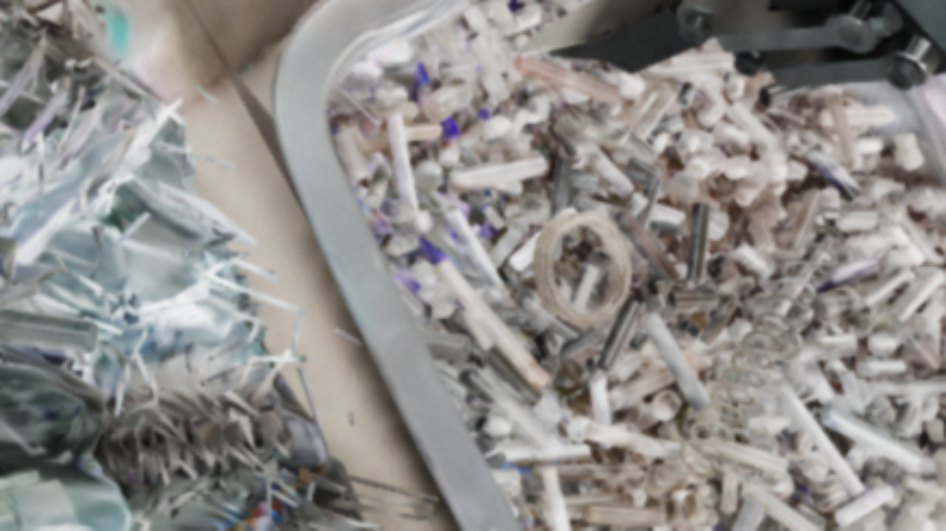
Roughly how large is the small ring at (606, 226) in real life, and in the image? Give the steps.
Actual size ~ 2.5 cm
Edge pixels: (581, 212), (581, 326)
Apparent size = 326 - 212 = 114 px
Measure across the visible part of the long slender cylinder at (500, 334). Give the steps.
Actual size ~ 3.6 cm
Edge pixels: (438, 263), (544, 385)
Apparent size = sqrt((544 - 438)**2 + (385 - 263)**2) = 162 px
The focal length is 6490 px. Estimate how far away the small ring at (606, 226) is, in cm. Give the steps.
Distance from the camera = focal length * actual size / apparent size = 6490 * 2.5 / 114 = 142.3 cm
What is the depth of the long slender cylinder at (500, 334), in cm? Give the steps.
Distance from the camera = focal length * actual size / apparent size = 6490 * 3.6 / 162 = 144.2 cm
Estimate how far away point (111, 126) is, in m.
1.357
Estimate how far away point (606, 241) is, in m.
1.426
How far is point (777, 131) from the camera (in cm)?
146.5
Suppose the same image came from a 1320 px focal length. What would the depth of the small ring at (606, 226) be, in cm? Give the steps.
Distance from the camera = focal length * actual size / apparent size = 1320 * 2.5 / 114 = 28.9 cm
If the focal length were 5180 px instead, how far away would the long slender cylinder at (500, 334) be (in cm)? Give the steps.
Distance from the camera = focal length * actual size / apparent size = 5180 * 3.6 / 162 = 115.1 cm
